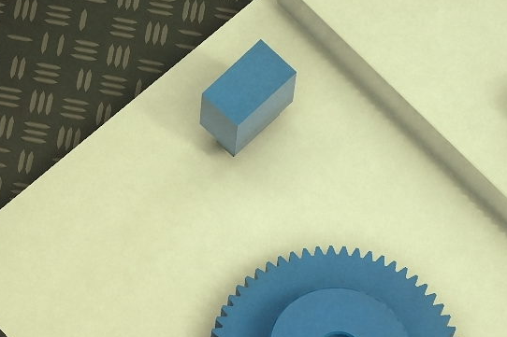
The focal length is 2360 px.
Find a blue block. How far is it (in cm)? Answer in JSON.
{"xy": [271, 91], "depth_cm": 57.6}
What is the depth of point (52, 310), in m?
0.58
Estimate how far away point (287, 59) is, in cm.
60.9
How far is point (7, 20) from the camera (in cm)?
61.5
